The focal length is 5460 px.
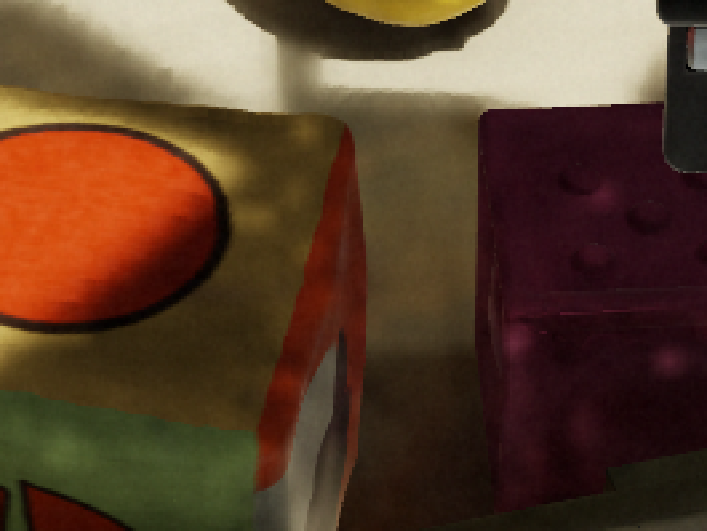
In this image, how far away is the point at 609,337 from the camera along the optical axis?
90.4cm

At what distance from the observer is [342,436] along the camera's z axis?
0.91m

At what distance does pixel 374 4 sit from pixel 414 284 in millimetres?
66

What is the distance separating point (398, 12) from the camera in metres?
1.02

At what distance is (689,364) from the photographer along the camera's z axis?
2.977 feet

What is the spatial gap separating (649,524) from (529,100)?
17.7 centimetres

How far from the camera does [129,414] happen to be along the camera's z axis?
2.758 feet

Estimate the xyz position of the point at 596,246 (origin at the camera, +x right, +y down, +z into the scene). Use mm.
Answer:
(40, -3, 910)

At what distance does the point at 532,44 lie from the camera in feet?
3.40

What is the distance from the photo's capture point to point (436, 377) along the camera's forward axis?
0.96m

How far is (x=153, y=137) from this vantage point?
885mm

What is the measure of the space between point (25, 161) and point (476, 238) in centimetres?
13.4

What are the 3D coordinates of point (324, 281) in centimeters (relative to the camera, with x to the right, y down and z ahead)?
(-0.5, 0.3, 87.0)

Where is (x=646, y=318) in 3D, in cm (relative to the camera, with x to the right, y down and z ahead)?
(4.8, 0.9, 89.9)

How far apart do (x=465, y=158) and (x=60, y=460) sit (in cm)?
18.5

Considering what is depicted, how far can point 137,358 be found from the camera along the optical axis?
0.84 m
